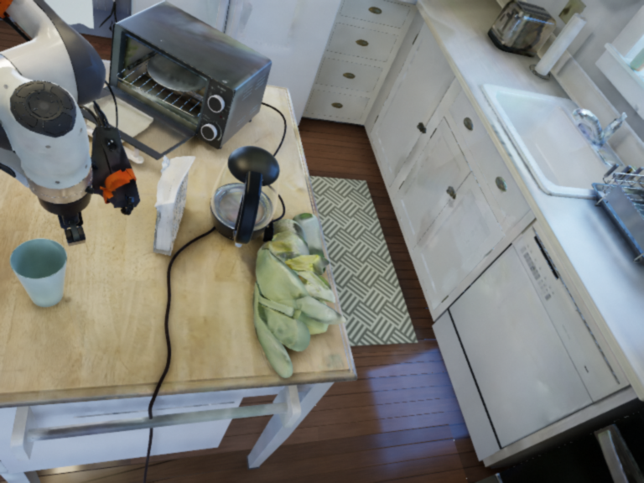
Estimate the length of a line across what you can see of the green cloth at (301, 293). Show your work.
Actual size ~ 18.7 cm
Endpoints: (253, 307), (330, 285)
Apparent size = sqrt((330 - 253)**2 + (307 - 285)**2) = 80 px
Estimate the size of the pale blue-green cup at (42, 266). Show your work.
Actual size ~ 13.3 cm
Endpoints: (26, 240), (62, 296)
Apparent size = sqrt((62 - 26)**2 + (296 - 240)**2) = 67 px
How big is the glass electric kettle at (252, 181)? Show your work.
Actual size ~ 22.7 cm
Endpoints: (226, 235), (268, 151)
Apparent size = sqrt((268 - 226)**2 + (235 - 151)**2) = 94 px
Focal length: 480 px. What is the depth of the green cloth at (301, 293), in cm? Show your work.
Depth = focal length * actual size / apparent size = 480 * 18.7 / 80 = 112.2 cm
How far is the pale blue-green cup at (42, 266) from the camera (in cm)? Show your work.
Depth = focal length * actual size / apparent size = 480 * 13.3 / 67 = 95.3 cm
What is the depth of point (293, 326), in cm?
101.8
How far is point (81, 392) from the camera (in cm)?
87.3
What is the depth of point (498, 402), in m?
1.870
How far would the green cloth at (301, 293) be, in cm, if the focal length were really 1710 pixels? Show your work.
Depth = focal length * actual size / apparent size = 1710 * 18.7 / 80 = 399.7 cm
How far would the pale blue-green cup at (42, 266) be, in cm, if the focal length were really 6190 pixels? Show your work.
Depth = focal length * actual size / apparent size = 6190 * 13.3 / 67 = 1228.8 cm
